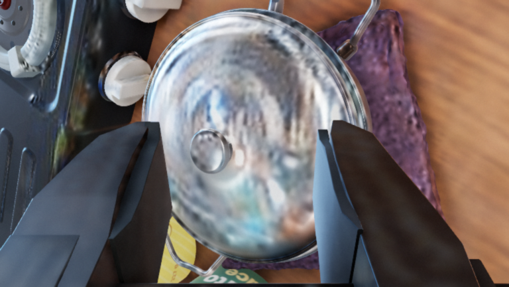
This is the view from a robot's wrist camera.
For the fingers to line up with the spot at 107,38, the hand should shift 71 millimeters left.
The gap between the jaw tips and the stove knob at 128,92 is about 146 millimeters.
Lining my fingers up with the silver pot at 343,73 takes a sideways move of 33 millimeters right.
